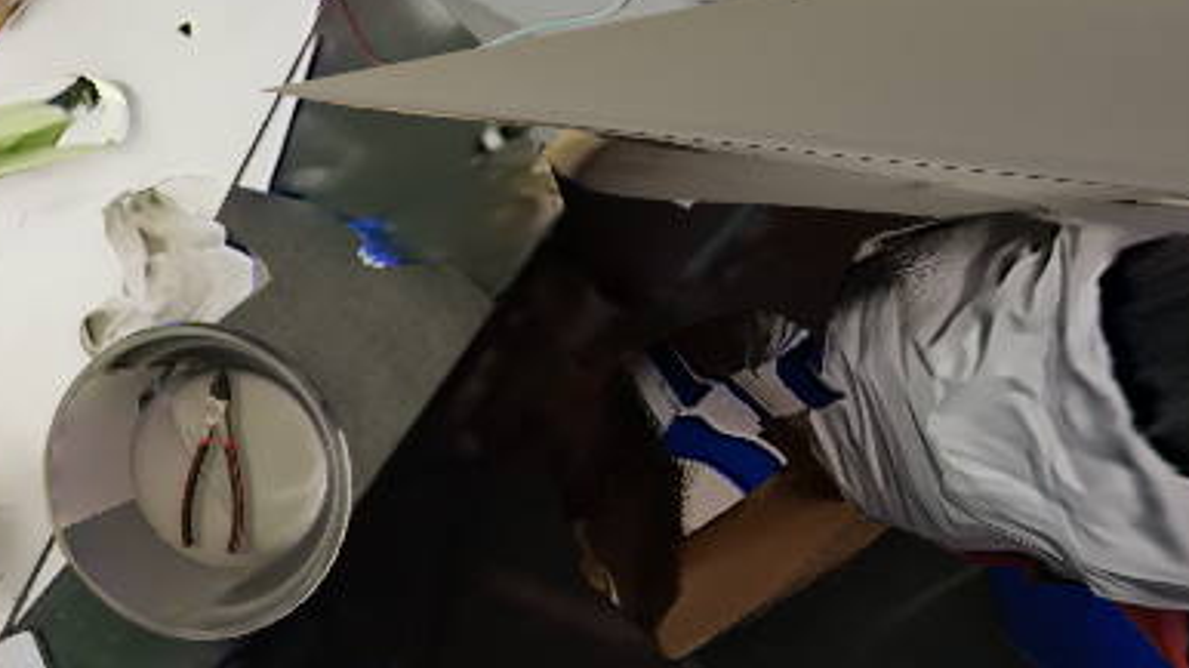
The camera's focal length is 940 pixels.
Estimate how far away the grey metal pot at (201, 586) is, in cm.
58.3
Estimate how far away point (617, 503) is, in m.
1.224
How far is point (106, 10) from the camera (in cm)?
63.0
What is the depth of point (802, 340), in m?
0.946
